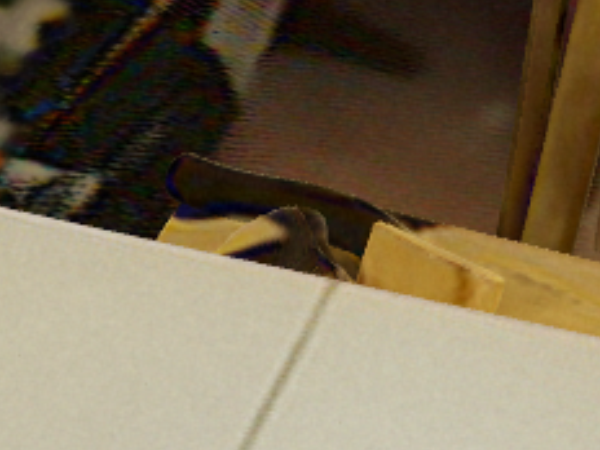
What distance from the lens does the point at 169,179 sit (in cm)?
234.3

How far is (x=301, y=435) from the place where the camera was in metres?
1.660

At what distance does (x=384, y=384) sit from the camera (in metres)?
1.707

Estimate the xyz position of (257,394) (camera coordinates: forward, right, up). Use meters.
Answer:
(1.686, -0.018, -0.071)

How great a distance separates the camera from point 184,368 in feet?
5.573

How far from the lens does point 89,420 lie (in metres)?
1.651

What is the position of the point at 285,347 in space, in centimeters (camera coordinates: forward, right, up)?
(172.5, -0.6, -5.3)

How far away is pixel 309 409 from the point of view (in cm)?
168.0

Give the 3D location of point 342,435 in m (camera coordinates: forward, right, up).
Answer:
(1.664, 0.018, -0.087)

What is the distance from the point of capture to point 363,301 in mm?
1771

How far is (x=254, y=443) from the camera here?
1650mm

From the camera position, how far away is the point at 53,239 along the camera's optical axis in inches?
70.44
